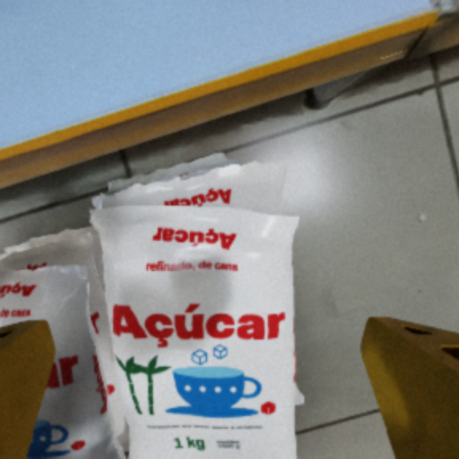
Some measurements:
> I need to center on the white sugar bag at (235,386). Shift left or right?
That's right.
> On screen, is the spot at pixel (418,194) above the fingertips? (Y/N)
Y.
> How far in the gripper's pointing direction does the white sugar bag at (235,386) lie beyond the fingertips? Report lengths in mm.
Roughly 91 millimetres.
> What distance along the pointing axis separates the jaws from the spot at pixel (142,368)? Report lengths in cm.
9.5 centimetres in the pointing direction.
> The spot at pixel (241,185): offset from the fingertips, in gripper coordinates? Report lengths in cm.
Move the gripper 3.1 centimetres right, 1.4 centimetres down and 17.5 centimetres forward.
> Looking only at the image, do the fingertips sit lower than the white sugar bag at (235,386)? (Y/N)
N.
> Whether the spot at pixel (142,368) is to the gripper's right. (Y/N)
N
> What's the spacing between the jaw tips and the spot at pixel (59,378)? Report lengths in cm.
approx 22.3 centimetres
